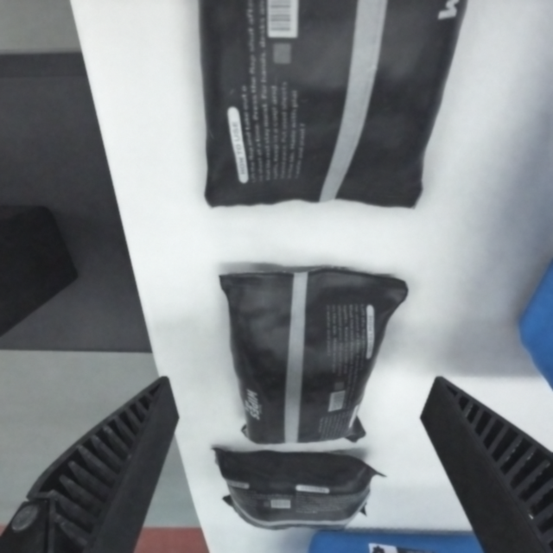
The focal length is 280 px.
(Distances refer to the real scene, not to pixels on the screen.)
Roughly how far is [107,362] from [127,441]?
1396 mm

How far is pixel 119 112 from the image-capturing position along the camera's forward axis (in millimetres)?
107

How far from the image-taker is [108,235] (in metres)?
0.50

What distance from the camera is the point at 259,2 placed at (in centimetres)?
6.9

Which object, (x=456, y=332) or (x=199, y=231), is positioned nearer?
(x=199, y=231)

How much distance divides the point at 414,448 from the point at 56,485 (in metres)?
0.23

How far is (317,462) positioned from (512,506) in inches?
6.49

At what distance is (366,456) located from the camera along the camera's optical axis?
0.23 m

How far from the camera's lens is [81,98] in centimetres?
39.6

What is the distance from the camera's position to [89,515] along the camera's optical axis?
0.07 m

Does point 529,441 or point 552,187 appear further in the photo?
point 552,187

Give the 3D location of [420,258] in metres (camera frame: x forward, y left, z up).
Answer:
(0.137, -0.071, 0.009)

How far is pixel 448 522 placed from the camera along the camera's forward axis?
28.3cm

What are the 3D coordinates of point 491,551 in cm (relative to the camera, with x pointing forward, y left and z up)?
(8.1, -6.2, -8.0)

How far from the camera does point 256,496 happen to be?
0.20 m

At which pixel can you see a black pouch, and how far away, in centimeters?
(289,498), 20.5 centimeters

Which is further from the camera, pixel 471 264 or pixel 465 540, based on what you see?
pixel 465 540

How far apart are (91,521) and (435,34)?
153mm
